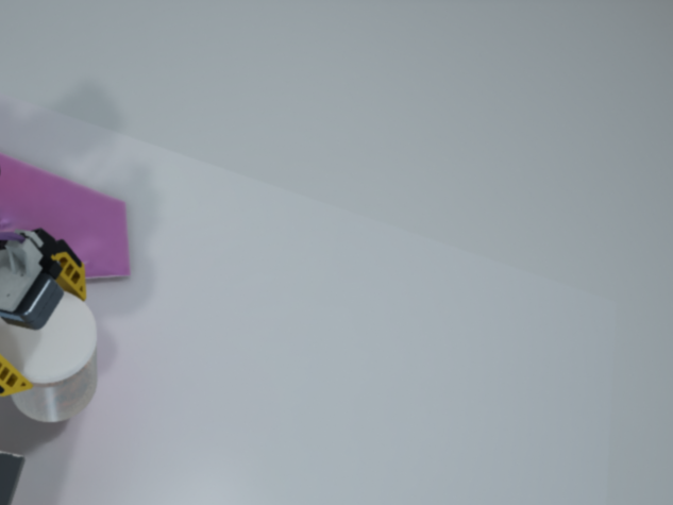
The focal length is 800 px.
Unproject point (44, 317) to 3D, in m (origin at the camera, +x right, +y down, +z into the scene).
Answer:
(-0.237, 0.052, 0.637)

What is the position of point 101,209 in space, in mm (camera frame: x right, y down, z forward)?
(-307, -55, 1026)

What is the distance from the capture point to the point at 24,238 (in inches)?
24.63

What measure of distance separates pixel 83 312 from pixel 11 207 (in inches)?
12.28

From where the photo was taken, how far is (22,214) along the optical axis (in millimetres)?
982

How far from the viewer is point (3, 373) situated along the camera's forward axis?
0.69 meters

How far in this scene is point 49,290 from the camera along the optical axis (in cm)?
63.8

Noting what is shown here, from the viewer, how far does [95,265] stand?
38.74 inches

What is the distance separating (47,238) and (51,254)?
15 mm

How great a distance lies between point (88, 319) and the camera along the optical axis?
2.436 ft

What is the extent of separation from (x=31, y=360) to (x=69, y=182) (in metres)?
0.40

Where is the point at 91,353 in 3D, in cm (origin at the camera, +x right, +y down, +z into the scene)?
(-23.0, 9.4, 74.0)

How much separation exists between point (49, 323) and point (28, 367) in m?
0.04

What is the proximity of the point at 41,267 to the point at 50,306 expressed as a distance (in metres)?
0.03

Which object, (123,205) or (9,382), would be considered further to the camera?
(123,205)

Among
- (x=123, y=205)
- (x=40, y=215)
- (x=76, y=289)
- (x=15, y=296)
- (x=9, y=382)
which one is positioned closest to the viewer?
(x=15, y=296)

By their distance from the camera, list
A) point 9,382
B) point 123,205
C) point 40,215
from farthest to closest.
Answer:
point 123,205 > point 40,215 > point 9,382

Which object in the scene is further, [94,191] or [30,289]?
[94,191]

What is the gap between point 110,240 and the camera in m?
1.01

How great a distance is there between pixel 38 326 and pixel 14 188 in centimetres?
42.6

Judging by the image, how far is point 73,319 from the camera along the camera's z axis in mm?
739

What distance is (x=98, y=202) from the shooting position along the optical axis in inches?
40.66

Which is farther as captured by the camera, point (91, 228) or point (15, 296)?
point (91, 228)
